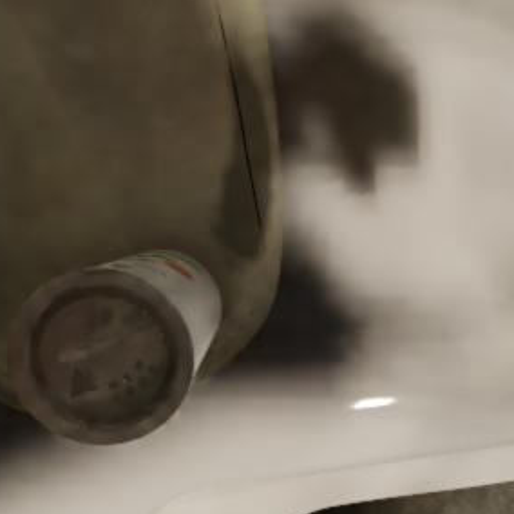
Give me the width of the salt container, please. (in cm) About 4.2 centimeters
